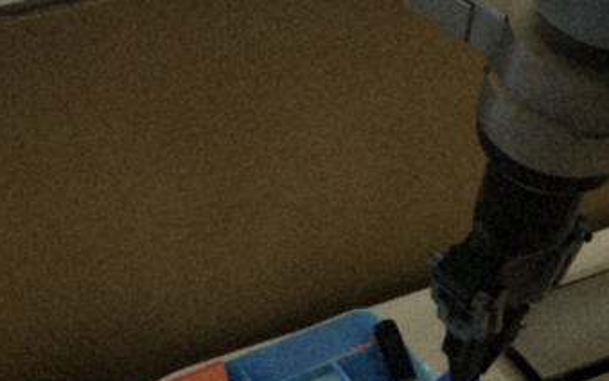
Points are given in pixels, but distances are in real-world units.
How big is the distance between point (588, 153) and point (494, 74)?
0.054 m

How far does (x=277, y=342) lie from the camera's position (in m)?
0.799

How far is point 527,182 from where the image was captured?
512 mm

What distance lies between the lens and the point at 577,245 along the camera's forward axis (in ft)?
1.975

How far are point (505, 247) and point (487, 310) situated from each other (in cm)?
3.1

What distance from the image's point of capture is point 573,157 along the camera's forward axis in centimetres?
49.3

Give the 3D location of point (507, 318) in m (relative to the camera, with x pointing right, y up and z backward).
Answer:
(0.110, -0.069, -0.630)

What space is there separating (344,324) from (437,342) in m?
0.145

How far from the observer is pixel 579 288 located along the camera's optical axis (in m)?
0.966

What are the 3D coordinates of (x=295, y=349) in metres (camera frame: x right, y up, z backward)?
(-0.006, -0.109, -0.808)

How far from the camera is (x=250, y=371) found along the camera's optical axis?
0.799m

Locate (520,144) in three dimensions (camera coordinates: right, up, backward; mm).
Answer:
(92, 20, -498)

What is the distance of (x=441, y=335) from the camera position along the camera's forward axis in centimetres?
94.3

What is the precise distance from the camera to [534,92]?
484 millimetres

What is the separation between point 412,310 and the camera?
98.0 cm
